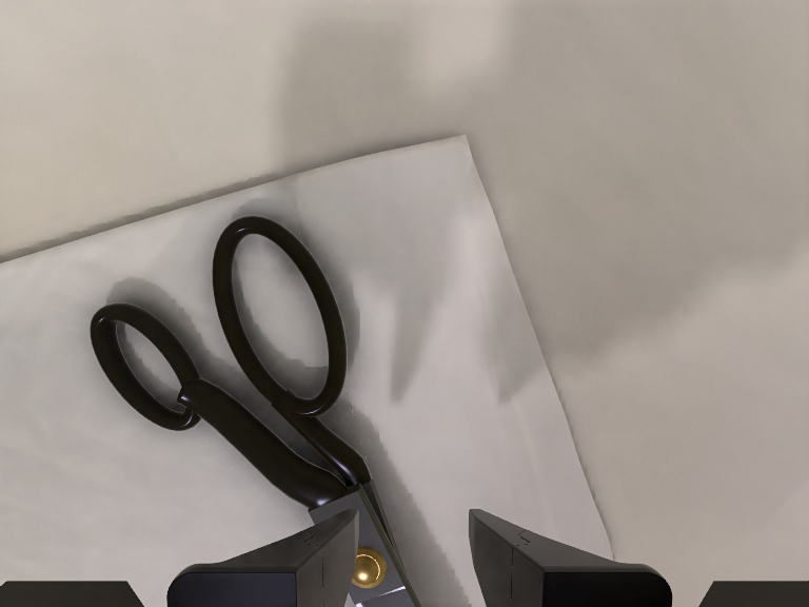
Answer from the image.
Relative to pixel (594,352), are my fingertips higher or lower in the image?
Lower.
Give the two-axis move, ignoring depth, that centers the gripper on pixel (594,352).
7.8cm right, then 5.2cm up.
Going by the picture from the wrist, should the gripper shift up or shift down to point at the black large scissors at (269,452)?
Up.
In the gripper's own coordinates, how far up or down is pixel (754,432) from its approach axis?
1.6cm up.
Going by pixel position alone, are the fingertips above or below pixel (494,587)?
Above.
